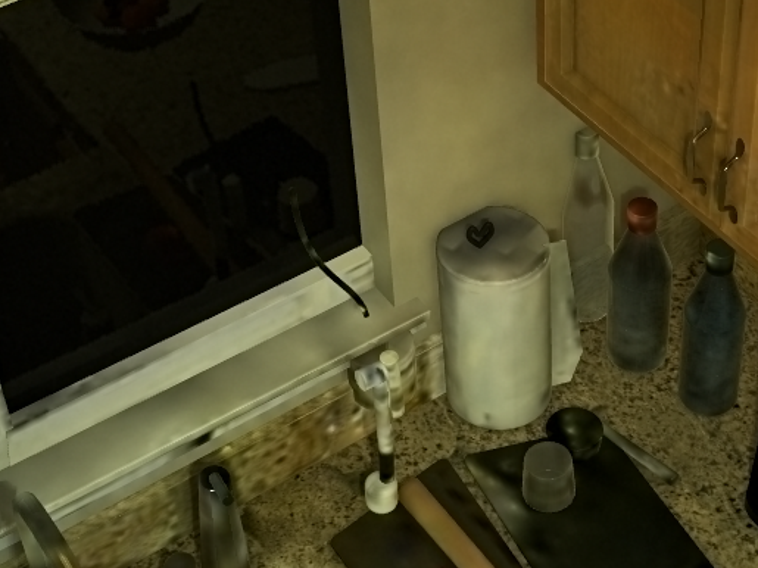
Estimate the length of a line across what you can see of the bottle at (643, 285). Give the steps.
Real span ≈ 8.7 cm
Opposite edges: (607, 283), (671, 287)
Apparent span = √((671 − 607)² + (287 − 283)²) = 64 px
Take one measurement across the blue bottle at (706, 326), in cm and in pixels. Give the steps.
Real span ≈ 8.1 cm
Opposite edges: (683, 325), (744, 329)
Apparent span = √((744 − 683)² + (329 − 325)²) = 61 px
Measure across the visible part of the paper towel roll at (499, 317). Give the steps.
Real span ≈ 18.9 cm
Opposite edges: (441, 322), (576, 311)
Apparent span = √((576 − 441)² + (322 − 311)²) = 135 px
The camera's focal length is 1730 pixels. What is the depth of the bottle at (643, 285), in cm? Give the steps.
Depth = focal length × real span ÷ apparent span = 1730 × 8.7 ÷ 64 = 235.2 cm
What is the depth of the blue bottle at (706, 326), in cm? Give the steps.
Depth = focal length × real span ÷ apparent span = 1730 × 8.1 ÷ 61 = 229.7 cm
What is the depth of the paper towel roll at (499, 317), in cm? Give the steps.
Depth = focal length × real span ÷ apparent span = 1730 × 18.9 ÷ 135 = 242.2 cm
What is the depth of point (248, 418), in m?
2.28
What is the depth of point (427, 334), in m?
2.43
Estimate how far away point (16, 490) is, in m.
2.15
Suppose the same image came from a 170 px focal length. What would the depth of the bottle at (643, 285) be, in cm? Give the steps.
Depth = focal length × real span ÷ apparent span = 170 × 8.7 ÷ 64 = 23.1 cm
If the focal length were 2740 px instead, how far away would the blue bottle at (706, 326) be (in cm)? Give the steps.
Depth = focal length × real span ÷ apparent span = 2740 × 8.1 ÷ 61 = 363.8 cm
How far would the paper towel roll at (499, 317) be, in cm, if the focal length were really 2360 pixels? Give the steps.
Depth = focal length × real span ÷ apparent span = 2360 × 18.9 ÷ 135 = 330.4 cm
